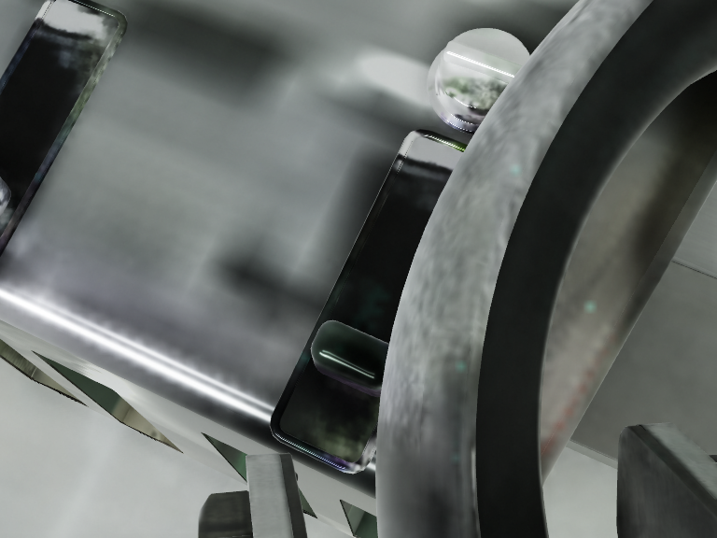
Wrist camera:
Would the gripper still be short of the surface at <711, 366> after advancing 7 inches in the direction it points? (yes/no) yes
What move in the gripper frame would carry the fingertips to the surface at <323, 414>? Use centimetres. 0.4 centimetres left, then 4.2 centimetres down, then 12.9 centimetres forward
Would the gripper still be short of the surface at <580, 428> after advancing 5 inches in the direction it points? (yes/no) yes
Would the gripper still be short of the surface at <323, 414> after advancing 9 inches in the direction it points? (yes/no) no
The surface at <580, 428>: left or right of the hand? right
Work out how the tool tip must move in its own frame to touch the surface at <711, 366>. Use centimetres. 19.4 centimetres right, then 10.1 centimetres down, then 31.8 centimetres forward
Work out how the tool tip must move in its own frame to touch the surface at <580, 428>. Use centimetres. 13.4 centimetres right, then 12.8 centimetres down, then 31.2 centimetres forward
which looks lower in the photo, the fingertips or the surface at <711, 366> the fingertips
